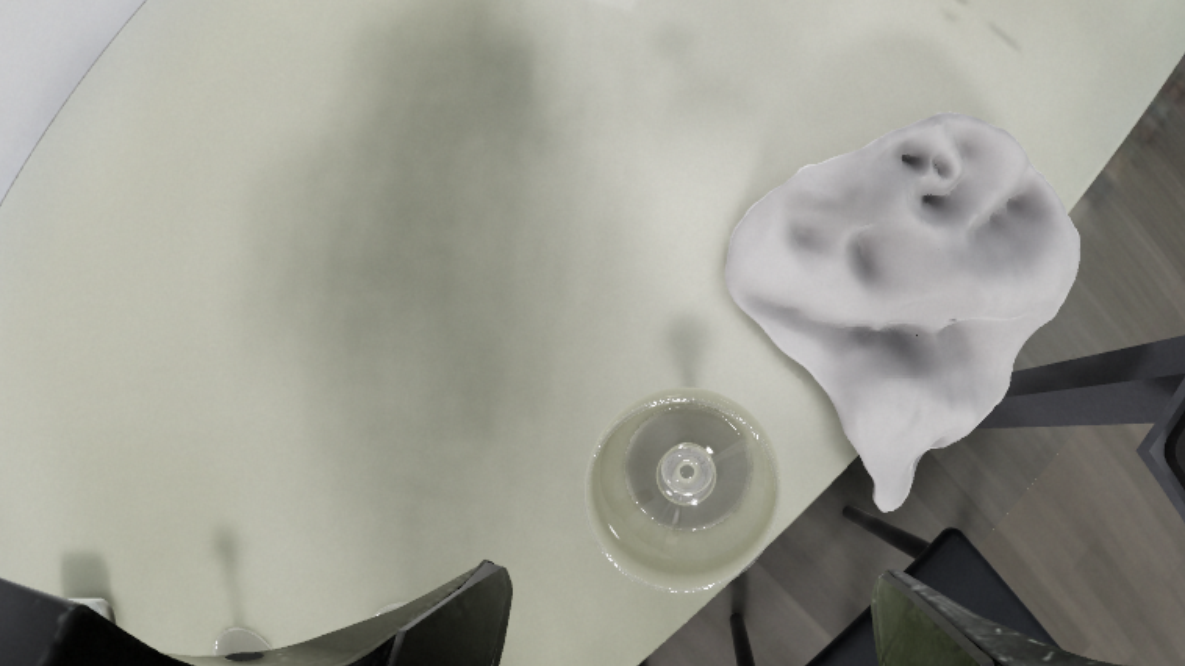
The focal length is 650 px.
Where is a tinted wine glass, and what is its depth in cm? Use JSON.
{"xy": [716, 486], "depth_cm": 23.4}
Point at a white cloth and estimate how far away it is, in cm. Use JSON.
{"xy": [921, 354], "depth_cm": 27.0}
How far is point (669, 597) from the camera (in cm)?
28.1
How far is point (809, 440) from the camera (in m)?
0.281
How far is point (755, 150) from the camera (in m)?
0.290
